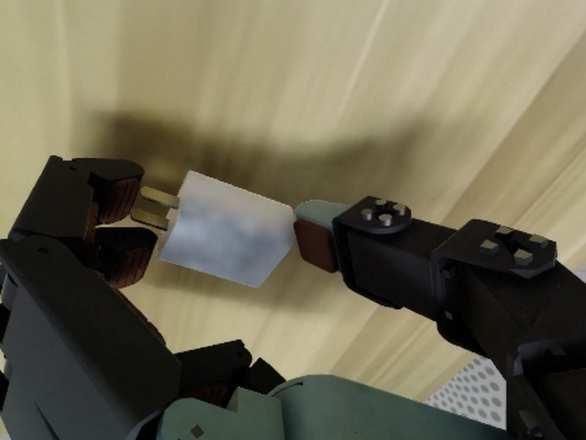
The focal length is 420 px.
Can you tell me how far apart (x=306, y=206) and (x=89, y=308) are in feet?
0.326

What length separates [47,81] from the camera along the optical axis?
0.474 feet

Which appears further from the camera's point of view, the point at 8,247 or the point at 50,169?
the point at 50,169

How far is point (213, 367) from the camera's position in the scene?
0.507 ft

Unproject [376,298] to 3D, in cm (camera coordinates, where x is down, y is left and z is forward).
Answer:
(2.7, -2.7, 15.1)

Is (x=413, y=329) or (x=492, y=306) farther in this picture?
(x=413, y=329)

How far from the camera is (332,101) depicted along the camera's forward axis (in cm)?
17.2

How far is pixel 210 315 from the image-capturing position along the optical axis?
0.265 meters

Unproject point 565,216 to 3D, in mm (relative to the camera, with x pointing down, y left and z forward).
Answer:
(-3, -140, 243)

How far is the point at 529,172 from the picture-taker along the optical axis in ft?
0.711

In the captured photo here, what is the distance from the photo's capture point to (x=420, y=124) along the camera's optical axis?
0.187m

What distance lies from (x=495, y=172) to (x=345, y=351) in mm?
168

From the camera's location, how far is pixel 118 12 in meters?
0.133

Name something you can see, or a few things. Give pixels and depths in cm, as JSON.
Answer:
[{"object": "white plug", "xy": [208, 231], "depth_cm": 15.4}]

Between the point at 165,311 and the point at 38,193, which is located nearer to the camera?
the point at 38,193

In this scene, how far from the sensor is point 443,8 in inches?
6.04

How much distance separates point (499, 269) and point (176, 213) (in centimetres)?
10.5

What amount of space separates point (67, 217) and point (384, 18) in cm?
12.5
